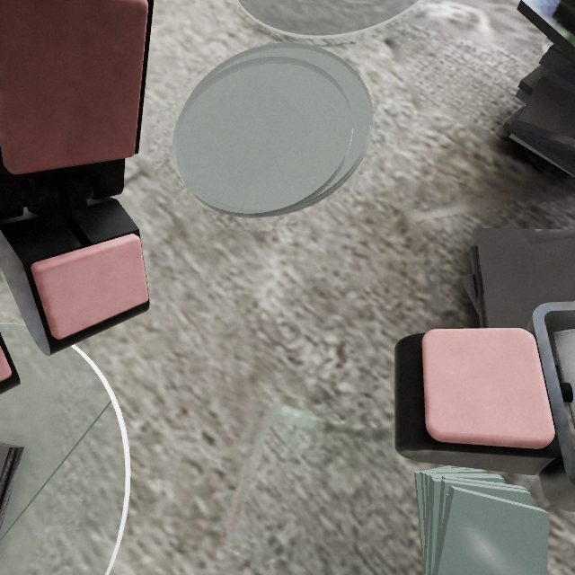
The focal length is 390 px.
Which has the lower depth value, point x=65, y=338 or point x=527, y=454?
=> Point x=527, y=454
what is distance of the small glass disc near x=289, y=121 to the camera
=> About 0.210 m
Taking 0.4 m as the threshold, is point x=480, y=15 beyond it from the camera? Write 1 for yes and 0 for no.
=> 0
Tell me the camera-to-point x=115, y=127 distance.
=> About 0.074 m
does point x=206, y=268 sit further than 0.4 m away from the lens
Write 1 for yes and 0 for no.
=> 0
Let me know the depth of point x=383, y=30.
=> About 0.238 m
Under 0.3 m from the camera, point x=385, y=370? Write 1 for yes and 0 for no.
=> 1
